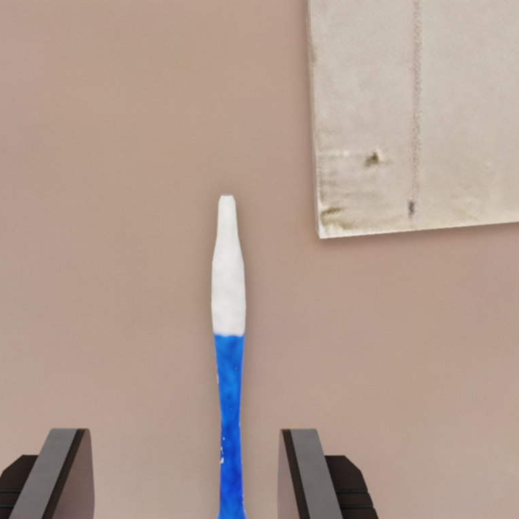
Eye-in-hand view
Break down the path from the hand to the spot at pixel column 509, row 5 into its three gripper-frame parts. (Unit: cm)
right by 8 centimetres, then up by 9 centimetres, then forward by 6 centimetres
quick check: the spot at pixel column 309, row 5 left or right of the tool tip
right
